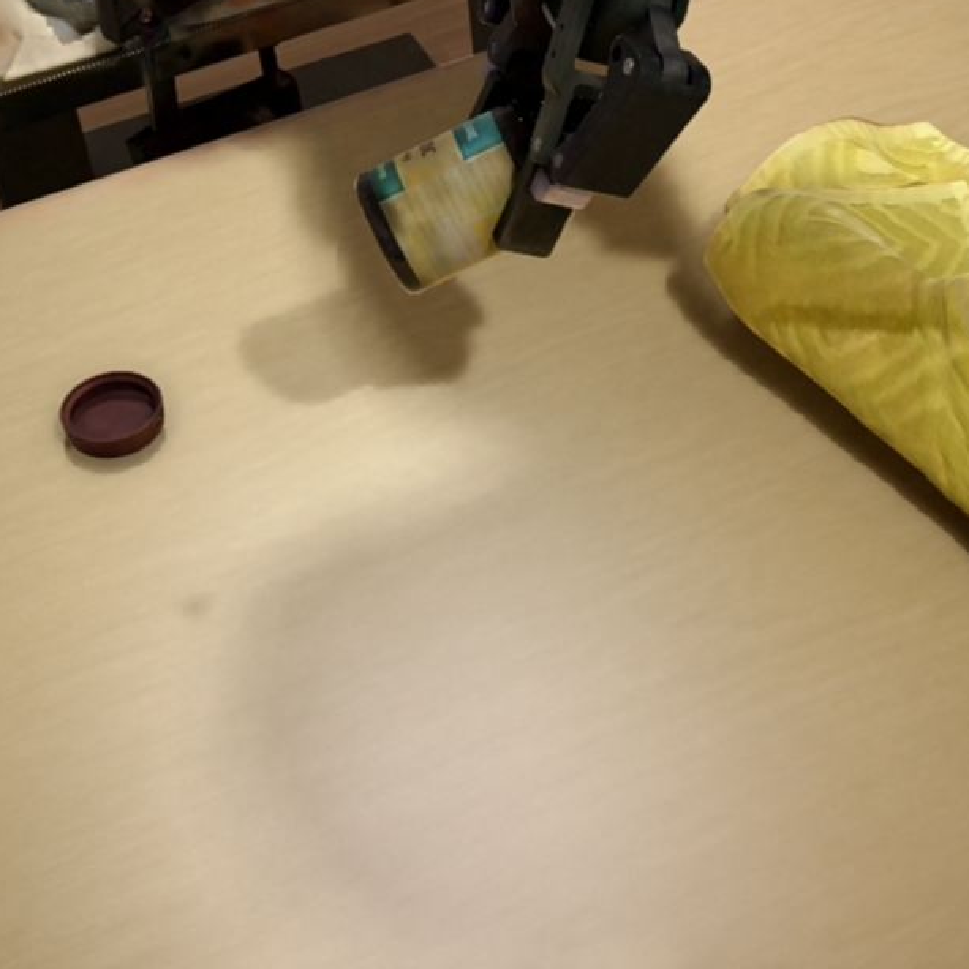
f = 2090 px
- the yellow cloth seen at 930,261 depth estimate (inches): 32.7
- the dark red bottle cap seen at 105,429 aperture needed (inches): 1.7
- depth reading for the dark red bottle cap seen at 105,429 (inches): 33.5
